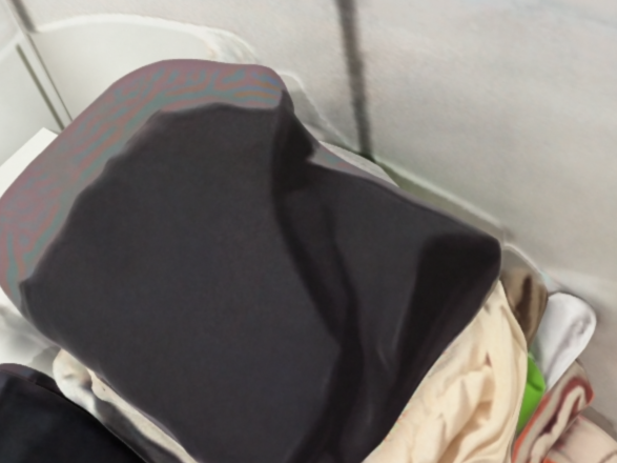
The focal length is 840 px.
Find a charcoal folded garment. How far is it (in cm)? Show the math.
Location: (316, 289)
Edges: (125, 401), (328, 149)
Apparent span = sqrt((328 - 125)^2 + (401 - 149)^2) = 324 px
Real span ≈ 13.8 cm
Depth = focal length * real span / apparent span = 840 * 13.8 / 324 = 35.8 cm
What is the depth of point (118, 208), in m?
0.376
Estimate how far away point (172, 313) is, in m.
0.345
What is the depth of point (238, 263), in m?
0.344
